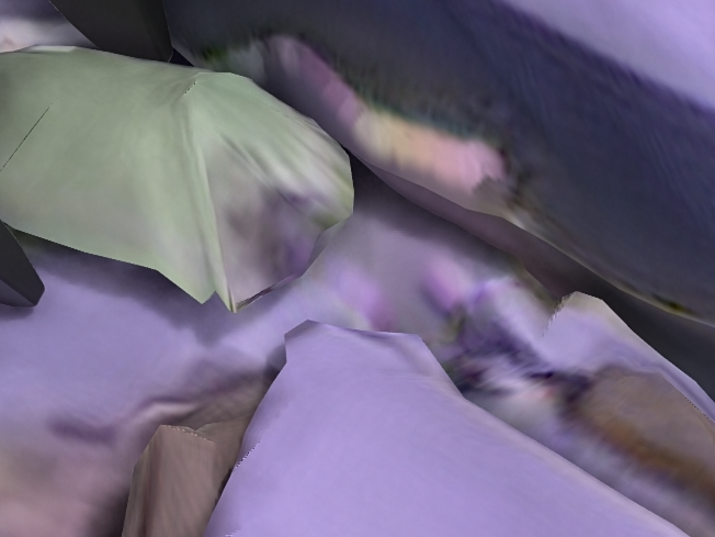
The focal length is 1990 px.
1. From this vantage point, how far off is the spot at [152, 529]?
32.1 centimetres.
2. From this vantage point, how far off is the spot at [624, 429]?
33.0 centimetres.
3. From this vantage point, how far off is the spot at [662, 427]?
32.6 centimetres.
